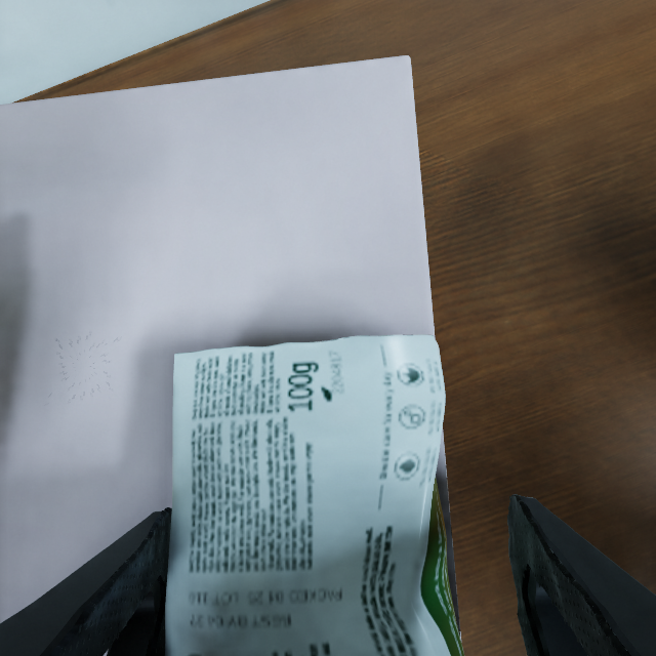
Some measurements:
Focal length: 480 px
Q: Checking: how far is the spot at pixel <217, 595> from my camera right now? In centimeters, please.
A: Approx. 8.2 cm
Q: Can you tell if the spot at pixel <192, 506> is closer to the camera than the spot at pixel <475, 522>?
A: Yes
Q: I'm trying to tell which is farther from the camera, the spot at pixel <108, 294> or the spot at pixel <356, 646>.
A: The spot at pixel <108, 294>
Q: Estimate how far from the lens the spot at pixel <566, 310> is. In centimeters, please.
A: Approx. 21.2 cm
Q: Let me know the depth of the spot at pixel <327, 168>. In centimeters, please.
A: Approx. 14.0 cm
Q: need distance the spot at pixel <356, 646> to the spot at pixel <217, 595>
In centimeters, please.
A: Approx. 2.5 cm
